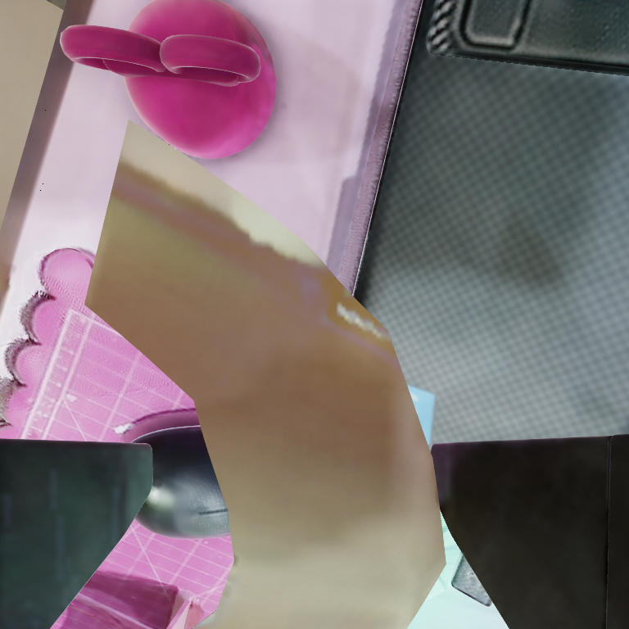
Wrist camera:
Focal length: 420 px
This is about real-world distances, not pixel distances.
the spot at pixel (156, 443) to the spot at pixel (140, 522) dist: 0.039 m
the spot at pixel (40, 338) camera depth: 0.193 m
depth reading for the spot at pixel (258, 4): 0.149 m
